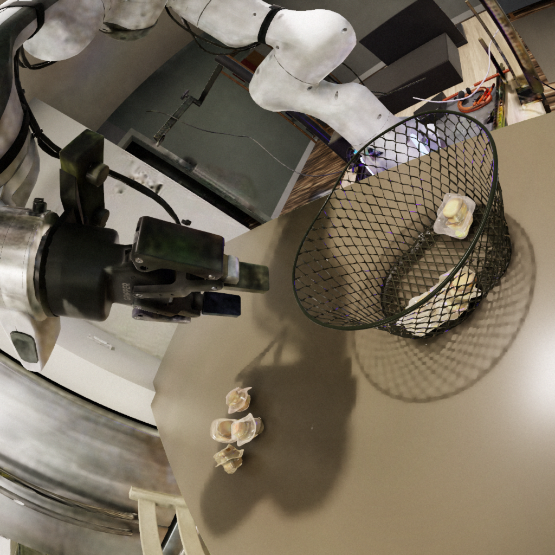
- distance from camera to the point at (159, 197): 28.7 cm
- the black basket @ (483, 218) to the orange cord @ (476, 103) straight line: 66.3 cm
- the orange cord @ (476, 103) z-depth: 48.8 cm
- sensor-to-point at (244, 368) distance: 46.2 cm
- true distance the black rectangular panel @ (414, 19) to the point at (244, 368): 122.5 cm
